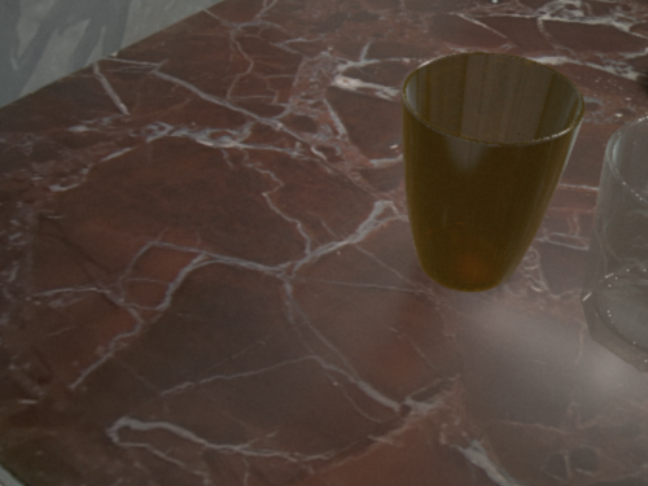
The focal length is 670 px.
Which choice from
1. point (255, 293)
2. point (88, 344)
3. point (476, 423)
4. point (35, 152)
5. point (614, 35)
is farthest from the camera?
point (614, 35)

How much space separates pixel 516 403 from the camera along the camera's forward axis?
28.4 cm

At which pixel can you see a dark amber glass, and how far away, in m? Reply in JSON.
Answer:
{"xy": [484, 171], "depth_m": 0.265}

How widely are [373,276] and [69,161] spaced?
0.209 metres

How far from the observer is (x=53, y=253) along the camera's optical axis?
0.360 m

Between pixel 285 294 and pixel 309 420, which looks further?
pixel 285 294

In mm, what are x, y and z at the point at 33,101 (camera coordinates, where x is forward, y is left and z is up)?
(475, 201, 98)

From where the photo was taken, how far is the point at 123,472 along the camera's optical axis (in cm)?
26.6

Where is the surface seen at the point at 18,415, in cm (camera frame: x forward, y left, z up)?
(28.6, 12.6, -7.1)

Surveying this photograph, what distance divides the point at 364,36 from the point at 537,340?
1.059ft

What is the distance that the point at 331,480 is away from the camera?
0.261 meters

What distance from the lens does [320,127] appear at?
1.459 ft

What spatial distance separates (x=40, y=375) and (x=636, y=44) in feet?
1.596

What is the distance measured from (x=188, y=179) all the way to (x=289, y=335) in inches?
5.41

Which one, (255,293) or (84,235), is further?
(84,235)

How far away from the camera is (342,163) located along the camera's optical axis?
0.414m

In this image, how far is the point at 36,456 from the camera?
27.2 centimetres

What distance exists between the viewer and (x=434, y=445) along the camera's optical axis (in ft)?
0.887
